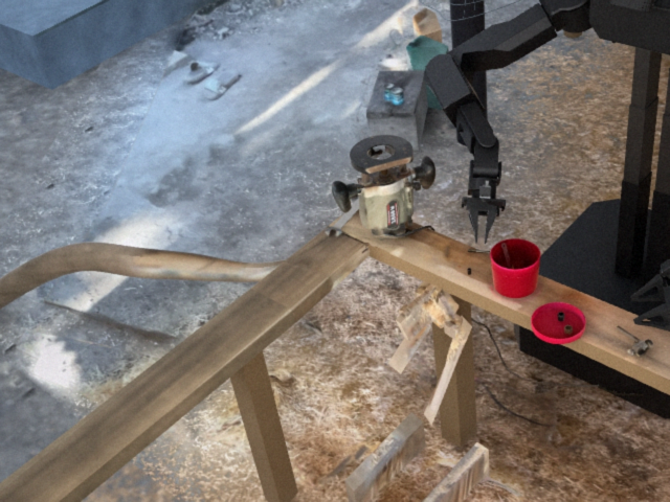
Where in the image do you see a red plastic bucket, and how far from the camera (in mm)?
(511, 278), 2150 mm

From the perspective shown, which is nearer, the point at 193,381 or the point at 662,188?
the point at 193,381

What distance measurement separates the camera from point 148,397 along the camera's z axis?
2.102 meters

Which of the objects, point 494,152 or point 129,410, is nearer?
point 129,410

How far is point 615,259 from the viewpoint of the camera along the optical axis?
2905 mm

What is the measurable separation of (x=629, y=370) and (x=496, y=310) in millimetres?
341

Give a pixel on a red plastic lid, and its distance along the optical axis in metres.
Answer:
(543, 315), 2.140 metres

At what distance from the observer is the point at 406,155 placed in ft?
7.476

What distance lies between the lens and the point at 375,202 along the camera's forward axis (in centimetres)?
234.6

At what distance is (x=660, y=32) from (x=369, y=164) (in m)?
0.736

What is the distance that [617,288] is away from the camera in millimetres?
2808

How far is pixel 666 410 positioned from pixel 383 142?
3.720ft

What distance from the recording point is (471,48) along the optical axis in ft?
7.779

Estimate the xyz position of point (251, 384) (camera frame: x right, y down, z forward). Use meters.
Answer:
(-0.205, 0.329, 2.314)

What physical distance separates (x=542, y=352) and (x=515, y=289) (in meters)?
0.772

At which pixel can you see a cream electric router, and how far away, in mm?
(391, 202), 2347 mm

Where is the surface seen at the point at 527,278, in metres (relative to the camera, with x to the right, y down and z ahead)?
(0.441, 0.064, 2.153)

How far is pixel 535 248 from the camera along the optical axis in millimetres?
2190

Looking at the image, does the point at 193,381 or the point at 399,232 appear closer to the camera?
the point at 193,381

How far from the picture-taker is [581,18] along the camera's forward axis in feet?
7.526
